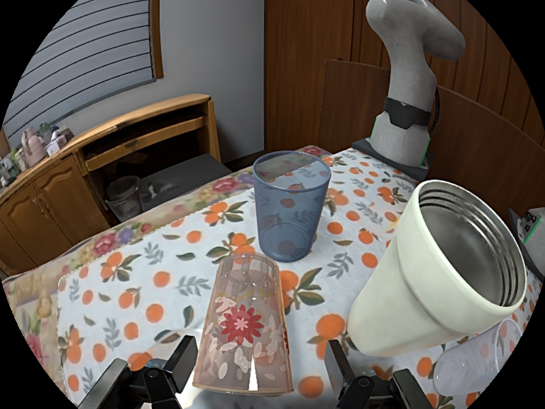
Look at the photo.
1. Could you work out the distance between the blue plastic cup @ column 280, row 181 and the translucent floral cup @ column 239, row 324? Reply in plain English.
Approximately 14.9 cm.
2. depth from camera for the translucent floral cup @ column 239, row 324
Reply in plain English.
Looks like 9.8 cm.
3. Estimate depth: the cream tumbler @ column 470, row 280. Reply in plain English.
Approximately 7.5 cm.
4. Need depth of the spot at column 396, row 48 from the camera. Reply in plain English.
Roughly 24.0 cm from the viewpoint.
